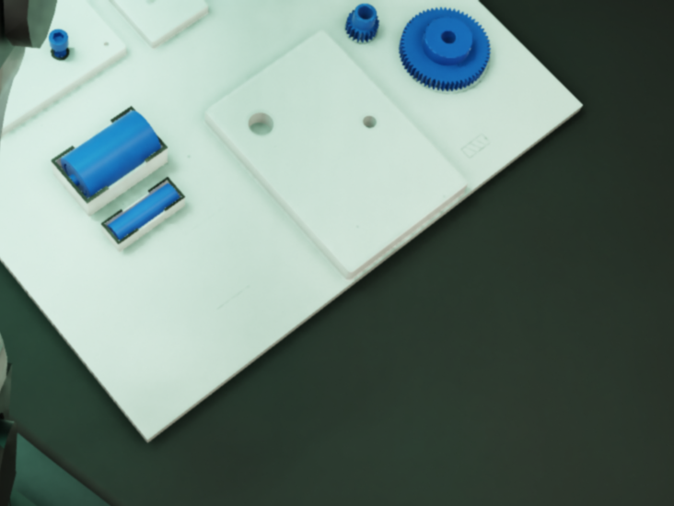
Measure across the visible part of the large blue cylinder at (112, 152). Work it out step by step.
True span ≈ 6.1 cm
Opposite edges: (72, 180), (151, 127)
Span in pixels = √((151 - 72)² + (180 - 127)²) = 95 px
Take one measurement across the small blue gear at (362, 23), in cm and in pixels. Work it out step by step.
True span ≈ 2.6 cm
Opposite edges: (356, 39), (370, 4)
Span in pixels = √((370 - 356)² + (39 - 4)²) = 38 px
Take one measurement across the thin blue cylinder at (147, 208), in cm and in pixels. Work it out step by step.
True span ≈ 5.0 cm
Opposite edges: (113, 233), (175, 190)
Span in pixels = √((175 - 113)² + (233 - 190)²) = 75 px
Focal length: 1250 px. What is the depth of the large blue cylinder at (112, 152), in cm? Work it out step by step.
Depth = focal length × true span / span in pixels = 1250 × 6.1 / 95 = 80.3 cm
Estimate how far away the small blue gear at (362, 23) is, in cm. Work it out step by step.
Depth = focal length × true span / span in pixels = 1250 × 2.6 / 38 = 85.5 cm
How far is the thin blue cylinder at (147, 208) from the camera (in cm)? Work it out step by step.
Depth = focal length × true span / span in pixels = 1250 × 5.0 / 75 = 83.3 cm
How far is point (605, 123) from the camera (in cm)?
87.1
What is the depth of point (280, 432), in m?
0.776
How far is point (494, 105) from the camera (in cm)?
86.2
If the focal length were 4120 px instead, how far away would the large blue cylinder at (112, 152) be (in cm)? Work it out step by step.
Depth = focal length × true span / span in pixels = 4120 × 6.1 / 95 = 264.5 cm
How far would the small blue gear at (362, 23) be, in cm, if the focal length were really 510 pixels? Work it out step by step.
Depth = focal length × true span / span in pixels = 510 × 2.6 / 38 = 34.9 cm
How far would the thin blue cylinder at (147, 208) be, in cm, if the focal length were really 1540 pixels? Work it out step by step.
Depth = focal length × true span / span in pixels = 1540 × 5.0 / 75 = 102.7 cm
